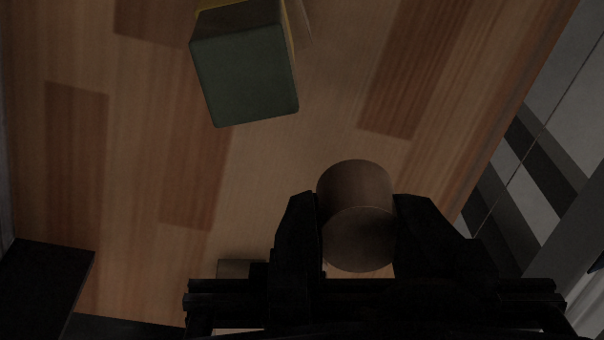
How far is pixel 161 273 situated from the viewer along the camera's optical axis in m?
0.306

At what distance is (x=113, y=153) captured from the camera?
0.258 m

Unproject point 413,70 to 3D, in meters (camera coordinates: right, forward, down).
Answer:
(0.052, 0.240, -0.046)

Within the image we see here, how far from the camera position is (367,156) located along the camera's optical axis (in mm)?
265

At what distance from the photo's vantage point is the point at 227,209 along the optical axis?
281 millimetres

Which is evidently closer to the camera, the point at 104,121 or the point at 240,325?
the point at 240,325

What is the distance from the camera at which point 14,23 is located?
22.0cm

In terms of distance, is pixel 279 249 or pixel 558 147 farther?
pixel 558 147

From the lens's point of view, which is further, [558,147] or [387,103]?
[558,147]

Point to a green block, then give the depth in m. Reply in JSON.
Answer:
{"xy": [254, 48], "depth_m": 0.142}

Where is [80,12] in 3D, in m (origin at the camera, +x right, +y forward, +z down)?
(-0.094, 0.219, -0.066)

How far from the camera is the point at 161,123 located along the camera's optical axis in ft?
0.820

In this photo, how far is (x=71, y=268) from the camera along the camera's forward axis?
279 mm

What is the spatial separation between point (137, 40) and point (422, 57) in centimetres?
12.7

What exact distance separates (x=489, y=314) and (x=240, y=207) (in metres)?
0.173

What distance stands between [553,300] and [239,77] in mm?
103

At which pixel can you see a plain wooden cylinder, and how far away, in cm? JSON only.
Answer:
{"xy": [349, 209], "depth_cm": 16.0}

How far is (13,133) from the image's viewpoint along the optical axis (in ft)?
0.819

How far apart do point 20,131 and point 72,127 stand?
0.083ft
